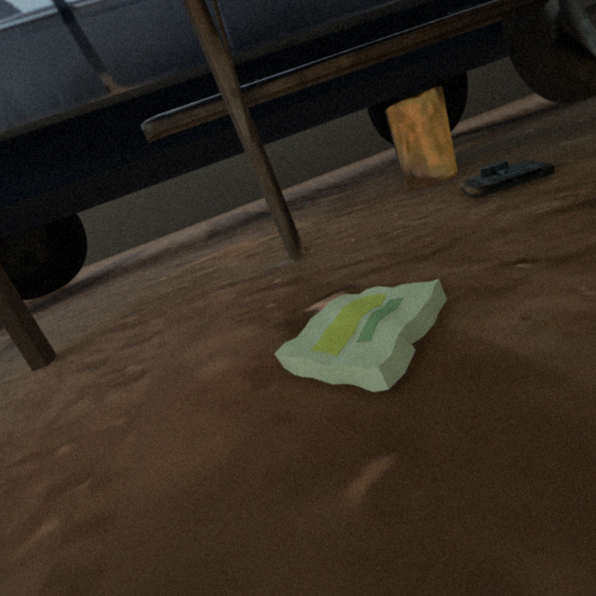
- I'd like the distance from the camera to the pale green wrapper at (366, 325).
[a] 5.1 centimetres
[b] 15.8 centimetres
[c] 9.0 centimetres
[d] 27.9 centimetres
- d
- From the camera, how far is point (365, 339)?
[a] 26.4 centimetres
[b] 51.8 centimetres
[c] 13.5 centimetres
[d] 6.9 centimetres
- a
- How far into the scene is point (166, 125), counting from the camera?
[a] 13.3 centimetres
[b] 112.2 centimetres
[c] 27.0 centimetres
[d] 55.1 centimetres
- b
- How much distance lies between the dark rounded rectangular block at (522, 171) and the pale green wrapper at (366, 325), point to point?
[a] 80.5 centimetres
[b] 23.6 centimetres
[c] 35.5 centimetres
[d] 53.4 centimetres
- d
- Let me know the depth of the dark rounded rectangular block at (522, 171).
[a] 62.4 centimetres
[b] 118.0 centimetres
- a
